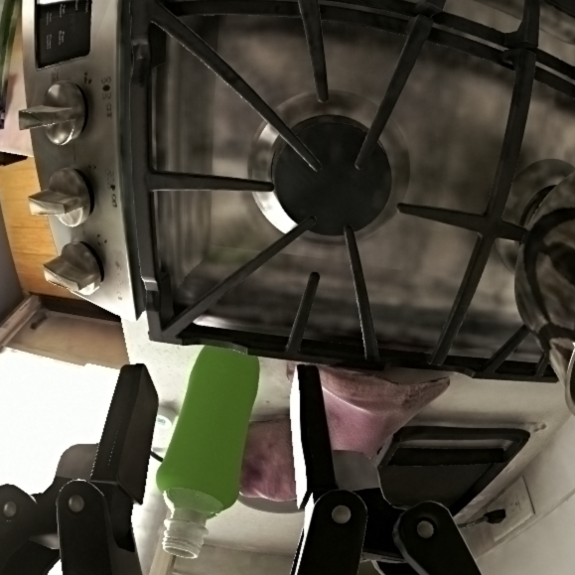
By my estimate, the green bottle located at (195,471) is 215 mm from the camera.
The distance from the camera to the steel saucepan located at (571,222) is 170 mm.
The scene depth at the range knob located at (87,264) is 269 mm.
From the range knob located at (87,264) to the green bottle located at (195,471) it is 189 mm.
As for pixel (98,333) and pixel (212,565), the farther away is pixel (98,333).
